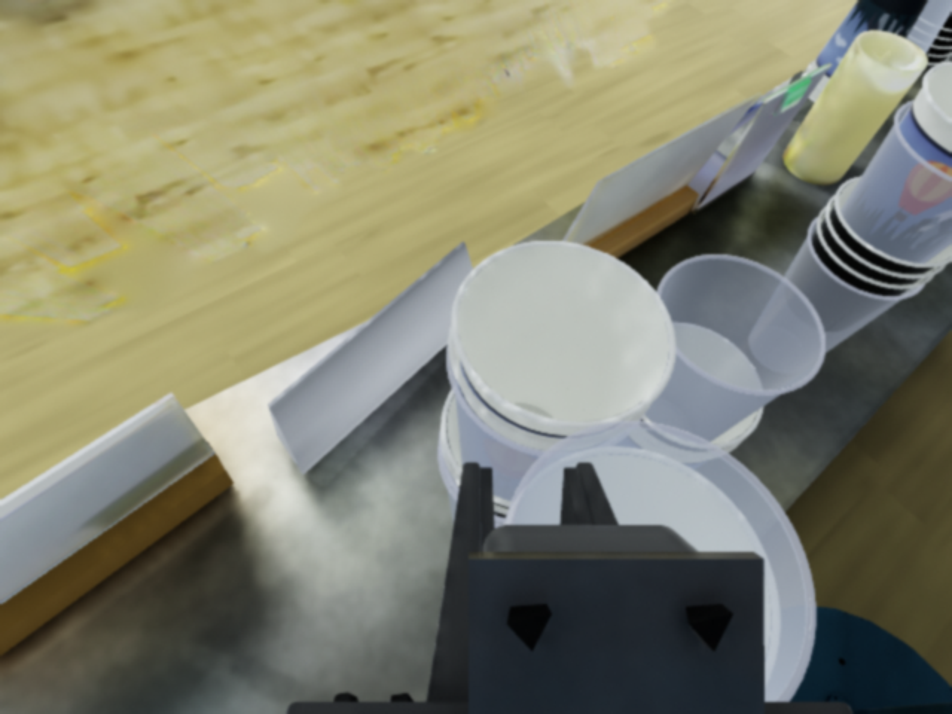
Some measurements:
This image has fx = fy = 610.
Query: What lateral correction lines the TCP up with the white folded sign located at x=386, y=341?
A) right by 8 centimetres B) left by 8 centimetres
Result: B
Query: Tell me the gap between the fingertips and the white sign located at x=153, y=452.
A) 18 centimetres B) 30 centimetres C) 53 centimetres
Result: B
Query: side-to-side offset of point x=436, y=359 from fingertips
A) left by 5 centimetres B) right by 5 centimetres
Result: A
Query: What distance separates the white folded sign located at x=386, y=341 from the camera?
A) 96 centimetres B) 24 centimetres C) 48 centimetres
Result: C
Query: How far should I advance the hand so its fingertips are level with point x=612, y=192?
A) 20 centimetres B) 38 centimetres C) 140 centimetres D) 73 centimetres
Result: B
Query: Work out how far point x=421, y=336 is from the camera's viewpoint.
A) 79 centimetres B) 52 centimetres C) 120 centimetres D) 34 centimetres
Result: B
Query: Tell me the horizontal and vertical moves to align the end effector with point x=612, y=192.
A) left by 10 centimetres and up by 2 centimetres B) right by 10 centimetres and up by 2 centimetres
Result: B
Query: Does point x=421, y=336 appear on the left or right relative to the tool tip?
A) left B) right
Result: A
